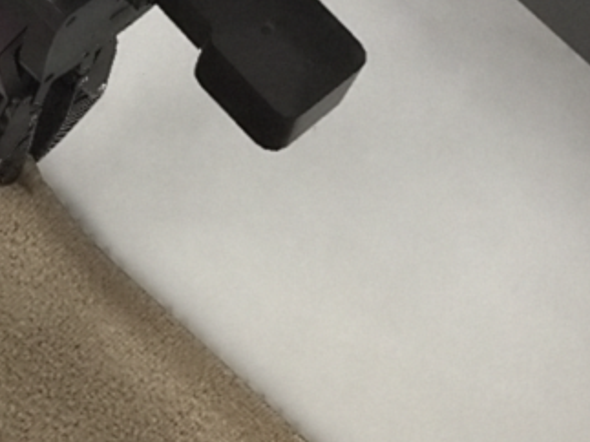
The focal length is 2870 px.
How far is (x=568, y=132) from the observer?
4.367 feet

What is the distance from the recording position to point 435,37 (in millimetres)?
1343

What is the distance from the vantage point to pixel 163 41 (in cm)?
132.1

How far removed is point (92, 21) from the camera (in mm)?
1121

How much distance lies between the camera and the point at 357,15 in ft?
4.402

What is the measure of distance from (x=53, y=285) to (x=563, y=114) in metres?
0.257

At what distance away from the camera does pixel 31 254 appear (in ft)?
4.111

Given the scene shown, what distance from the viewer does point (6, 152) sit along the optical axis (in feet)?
3.940

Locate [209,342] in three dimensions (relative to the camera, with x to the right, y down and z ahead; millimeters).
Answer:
(-38, 53, 1260)

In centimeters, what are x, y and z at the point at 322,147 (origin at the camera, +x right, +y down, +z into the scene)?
(1.3, -3.4, 130.9)

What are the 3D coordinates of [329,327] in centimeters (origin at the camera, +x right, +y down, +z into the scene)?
(1.5, 4.7, 127.1)

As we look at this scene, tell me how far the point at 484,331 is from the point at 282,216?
0.342 feet

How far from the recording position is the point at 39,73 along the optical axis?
44.20 inches

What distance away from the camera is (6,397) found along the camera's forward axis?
1.226 meters
